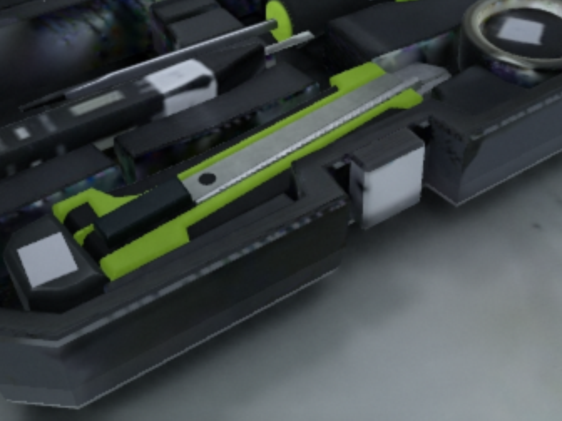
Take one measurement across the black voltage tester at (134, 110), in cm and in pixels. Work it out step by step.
True size ≈ 1.6 cm
Edges: (124, 83), (140, 126)
Size in pixels = √((140 - 124)² + (126 - 83)²) = 46 px
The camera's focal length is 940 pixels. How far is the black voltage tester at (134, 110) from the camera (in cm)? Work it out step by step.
Distance = focal length · true size / size in pixels = 940 · 1.6 / 46 = 32.7 cm
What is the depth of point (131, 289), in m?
0.236
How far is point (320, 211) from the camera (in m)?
0.260
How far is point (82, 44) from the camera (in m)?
0.353
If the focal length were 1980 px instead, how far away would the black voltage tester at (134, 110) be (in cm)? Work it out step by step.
Distance = focal length · true size / size in pixels = 1980 · 1.6 / 46 = 68.9 cm
